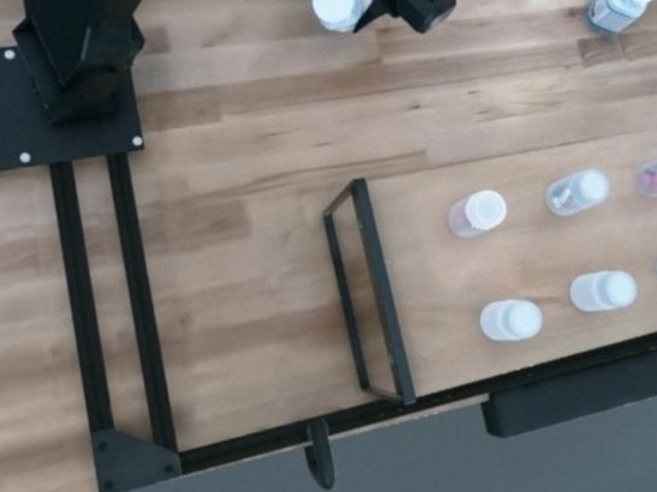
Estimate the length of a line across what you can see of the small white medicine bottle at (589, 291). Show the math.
Physical size: about 3.4 cm
Endpoints: (588, 273), (592, 310)
Apparent size = sqrt((592 - 588)^2 + (310 - 273)^2) = 37 px
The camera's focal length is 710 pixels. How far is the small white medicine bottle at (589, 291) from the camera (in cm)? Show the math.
Depth = focal length * physical size / apparent size = 710 * 3.4 / 37 = 65.2 cm
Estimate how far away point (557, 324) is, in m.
0.661
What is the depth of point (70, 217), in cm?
70.5
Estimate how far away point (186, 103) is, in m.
0.771
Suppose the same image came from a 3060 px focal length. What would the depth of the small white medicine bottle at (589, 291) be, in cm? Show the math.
Depth = focal length * physical size / apparent size = 3060 * 3.4 / 37 = 281.2 cm
